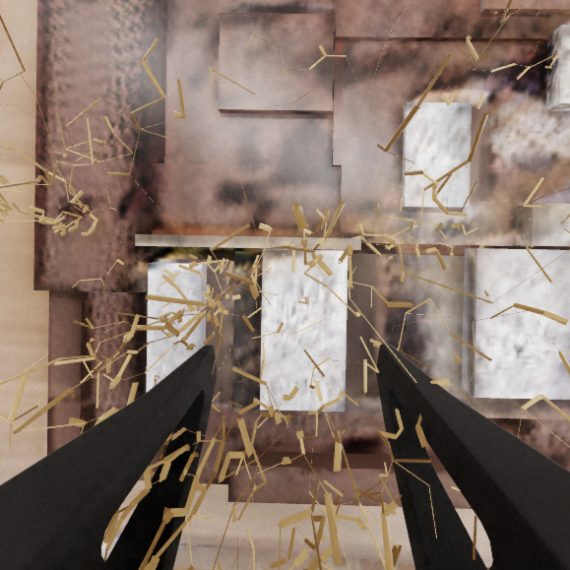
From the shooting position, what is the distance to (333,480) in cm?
17.4

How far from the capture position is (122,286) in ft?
0.57

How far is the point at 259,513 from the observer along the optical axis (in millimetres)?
220

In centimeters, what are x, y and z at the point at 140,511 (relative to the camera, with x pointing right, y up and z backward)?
(-3.7, -5.7, -9.0)

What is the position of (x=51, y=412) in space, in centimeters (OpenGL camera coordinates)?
(-13.6, -7.2, -19.9)

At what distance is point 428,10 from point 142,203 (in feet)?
0.59

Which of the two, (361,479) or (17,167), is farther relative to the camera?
(17,167)

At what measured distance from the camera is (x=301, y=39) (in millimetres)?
143

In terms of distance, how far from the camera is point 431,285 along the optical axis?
6.37 inches

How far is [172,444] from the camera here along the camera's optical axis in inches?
3.90

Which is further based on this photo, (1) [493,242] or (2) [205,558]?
(2) [205,558]

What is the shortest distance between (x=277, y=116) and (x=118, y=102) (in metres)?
0.09

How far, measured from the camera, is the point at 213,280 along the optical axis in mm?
172

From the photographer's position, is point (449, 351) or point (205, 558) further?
point (205, 558)

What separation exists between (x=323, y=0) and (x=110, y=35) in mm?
117

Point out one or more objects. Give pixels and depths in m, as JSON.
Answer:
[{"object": "brown architectural model", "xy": [278, 136], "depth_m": 0.155}]

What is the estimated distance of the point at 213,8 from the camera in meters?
0.15

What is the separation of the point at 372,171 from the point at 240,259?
0.08 m
